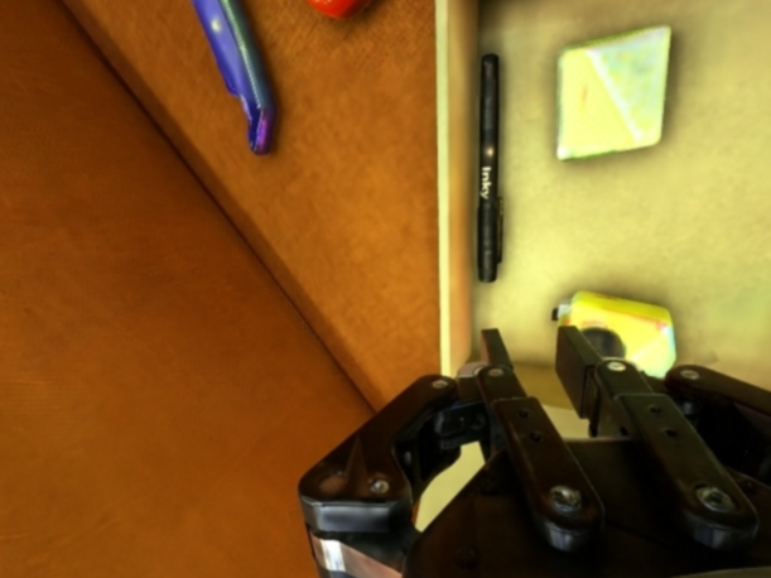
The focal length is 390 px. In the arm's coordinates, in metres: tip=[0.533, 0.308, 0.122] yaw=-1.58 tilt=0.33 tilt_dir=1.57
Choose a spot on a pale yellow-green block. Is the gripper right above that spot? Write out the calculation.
Pale yellow-green block: pixel (589, 94)
Where the gripper would land: (552, 276)
Gap right in the image ≈ 0.014 m
Gap up in the image ≈ 0.104 m
Image right, in the arm's axes = (cos(yaw), sin(yaw)) = (cos(-1.58), sin(-1.58)) = (-0.009, -1.000)
Image up, in the arm's axes = (-sin(yaw), cos(yaw)) = (1.000, -0.009)
Move = gap right × image right + gap up × image up = 0.014 × (-0.009, -1.000) + 0.104 × (1.000, -0.009) = (0.104, -0.015) m
Goal = tip + move = (0.533, 0.308) + (0.104, -0.015) = (0.637, 0.293) m
Distance to move = √(0.104² + (-0.015)²) = 0.105 m
Lined up (within 0.02 m)? 0.105 ≥ 0.02, so no
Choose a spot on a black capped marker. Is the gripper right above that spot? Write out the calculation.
Black capped marker: pixel (492, 229)
Where the gripper would land: (552, 276)
Gap right in the image ≈ -0.039 m
Gap up in the image ≈ 0.035 m
Image right, in the arm's axes = (cos(yaw), sin(yaw)) = (cos(-1.58), sin(-1.58)) = (-0.009, -1.000)
Image up, in the arm's axes = (-sin(yaw), cos(yaw)) = (1.000, -0.009)
Move = gap right × image right + gap up × image up = -0.039 × (-0.009, -1.000) + 0.035 × (1.000, -0.009) = (0.035, 0.039) m
Goal = tip + move = (0.533, 0.308) + (0.035, 0.039) = (0.568, 0.347) m
Distance to move = √(0.035² + 0.039²) = 0.052 m
Lined up (within 0.02 m)? 0.052 ≥ 0.02, so no
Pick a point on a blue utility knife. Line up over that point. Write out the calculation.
Blue utility knife: pixel (232, 19)
Where the gripper would land: (552, 276)
Gap right in the image ≈ -0.227 m
Gap up in the image ≈ 0.181 m
Image right, in the arm's axes = (cos(yaw), sin(yaw)) = (cos(-1.58), sin(-1.58)) = (-0.009, -1.000)
Image up, in the arm's axes = (-sin(yaw), cos(yaw)) = (1.000, -0.009)
Move = gap right × image right + gap up × image up = -0.227 × (-0.009, -1.000) + 0.181 × (1.000, -0.009) = (0.183, 0.225) m
Goal = tip + move = (0.533, 0.308) + (0.183, 0.225) = (0.716, 0.533) m
Distance to move = √(0.183² + 0.225²) = 0.290 m
Lined up already (within 0.02 m)? 0.290 ≥ 0.02, so no
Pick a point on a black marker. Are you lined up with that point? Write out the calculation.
Black marker: pixel (491, 126)
Where the gripper would land: (552, 276)
Gap right in the image ≈ -0.041 m
Gap up in the image ≈ 0.096 m
Image right, in the arm's axes = (cos(yaw), sin(yaw)) = (cos(-1.58), sin(-1.58)) = (-0.009, -1.000)
Image up, in the arm's axes = (-sin(yaw), cos(yaw)) = (1.000, -0.009)
Move = gap right × image right + gap up × image up = -0.041 × (-0.009, -1.000) + 0.096 × (1.000, -0.009) = (0.096, 0.040) m
Goal = tip + move = (0.533, 0.308) + (0.096, 0.040) = (0.629, 0.348) m
Distance to move = √(0.096² + 0.040²) = 0.104 m
Lined up (within 0.02 m)? 0.104 ≥ 0.02, so no
